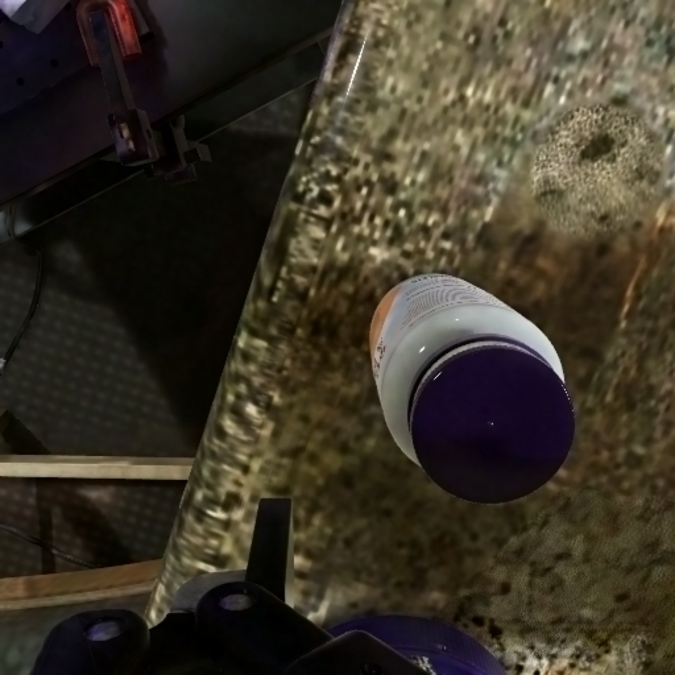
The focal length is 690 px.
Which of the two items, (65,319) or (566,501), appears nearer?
(566,501)

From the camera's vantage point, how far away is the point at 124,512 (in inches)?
51.29

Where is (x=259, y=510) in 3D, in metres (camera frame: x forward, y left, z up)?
(0.143, 0.016, -0.036)

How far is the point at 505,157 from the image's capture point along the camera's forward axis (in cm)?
25.0

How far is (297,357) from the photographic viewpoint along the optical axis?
0.870ft

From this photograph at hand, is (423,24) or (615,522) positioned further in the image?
(615,522)

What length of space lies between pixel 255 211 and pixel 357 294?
3.153ft

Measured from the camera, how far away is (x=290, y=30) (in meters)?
0.454

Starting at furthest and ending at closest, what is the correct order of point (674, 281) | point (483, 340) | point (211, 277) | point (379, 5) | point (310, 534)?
point (211, 277) → point (310, 534) → point (674, 281) → point (379, 5) → point (483, 340)

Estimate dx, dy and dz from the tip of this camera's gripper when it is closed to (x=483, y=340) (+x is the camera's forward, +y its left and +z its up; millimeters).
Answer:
(0, -1, 40)

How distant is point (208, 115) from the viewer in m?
1.084

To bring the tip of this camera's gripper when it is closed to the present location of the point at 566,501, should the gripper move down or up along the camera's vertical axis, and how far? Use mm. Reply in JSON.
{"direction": "down", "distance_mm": 25}

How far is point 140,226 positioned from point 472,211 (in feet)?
3.363

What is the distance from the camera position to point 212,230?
47.02 inches

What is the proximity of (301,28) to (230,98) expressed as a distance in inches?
26.16

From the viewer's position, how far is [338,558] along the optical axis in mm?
283

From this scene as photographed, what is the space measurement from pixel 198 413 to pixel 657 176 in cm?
109.5

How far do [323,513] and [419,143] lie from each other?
0.148m

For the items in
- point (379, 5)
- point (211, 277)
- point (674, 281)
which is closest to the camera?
point (379, 5)

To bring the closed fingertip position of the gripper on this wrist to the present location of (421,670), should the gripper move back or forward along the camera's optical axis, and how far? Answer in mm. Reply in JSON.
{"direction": "back", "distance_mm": 82}

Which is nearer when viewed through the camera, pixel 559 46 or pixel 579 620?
pixel 559 46

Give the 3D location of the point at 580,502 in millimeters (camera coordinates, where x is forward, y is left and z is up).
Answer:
(279, -98, -67)

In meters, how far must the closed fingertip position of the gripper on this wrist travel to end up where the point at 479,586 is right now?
0.138

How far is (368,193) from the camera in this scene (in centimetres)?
25.2

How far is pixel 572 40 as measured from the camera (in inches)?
9.53

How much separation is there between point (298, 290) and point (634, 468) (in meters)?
0.151

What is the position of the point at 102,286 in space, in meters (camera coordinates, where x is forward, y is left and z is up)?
(1.213, 0.412, 0.089)
